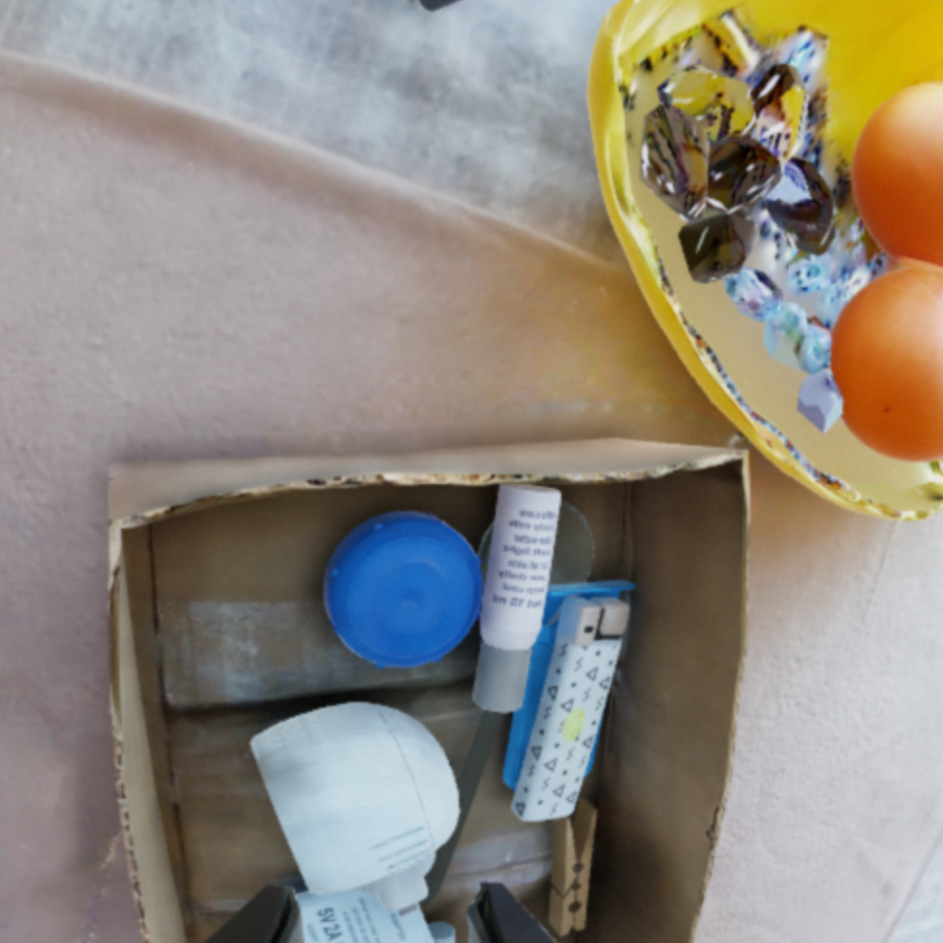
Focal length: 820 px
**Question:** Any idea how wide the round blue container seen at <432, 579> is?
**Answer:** ~1.9 inches

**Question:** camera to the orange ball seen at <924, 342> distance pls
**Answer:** ~9.2 inches

